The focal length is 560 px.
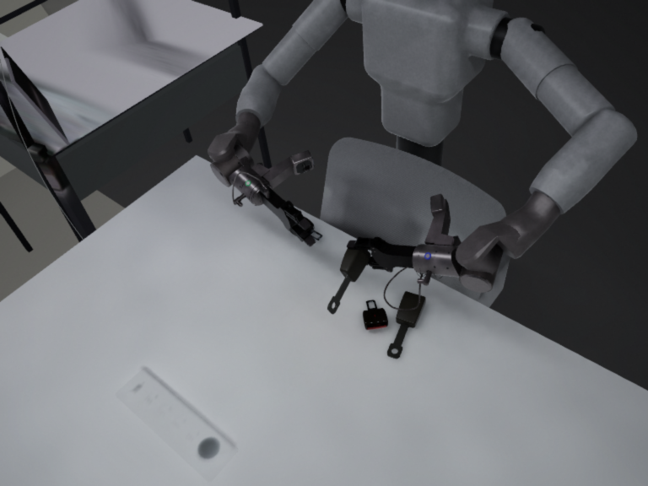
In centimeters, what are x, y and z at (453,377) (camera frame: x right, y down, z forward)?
(26.4, 27.4, 114.0)

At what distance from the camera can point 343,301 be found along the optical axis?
1293mm

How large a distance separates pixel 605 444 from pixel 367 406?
0.44 metres

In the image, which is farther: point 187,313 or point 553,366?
point 187,313

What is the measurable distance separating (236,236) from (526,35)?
2.707ft

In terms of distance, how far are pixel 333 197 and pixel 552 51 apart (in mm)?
615

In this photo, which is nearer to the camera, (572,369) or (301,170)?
(572,369)

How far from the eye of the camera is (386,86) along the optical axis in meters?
1.38

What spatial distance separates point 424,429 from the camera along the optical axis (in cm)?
107.2

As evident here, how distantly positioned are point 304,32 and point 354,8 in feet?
0.46

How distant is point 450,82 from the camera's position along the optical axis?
1251mm

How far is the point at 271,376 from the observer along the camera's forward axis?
1178 millimetres

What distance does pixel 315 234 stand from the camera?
4.743 feet

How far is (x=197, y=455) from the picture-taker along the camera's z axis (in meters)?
1.08

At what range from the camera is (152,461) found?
1.08m

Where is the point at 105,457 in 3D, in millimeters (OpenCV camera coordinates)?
(-427, 419, 1091)

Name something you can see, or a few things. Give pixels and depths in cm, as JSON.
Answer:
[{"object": "black seat belt buckle", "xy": [350, 262], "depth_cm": 113.2}]

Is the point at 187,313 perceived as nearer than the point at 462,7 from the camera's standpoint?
No
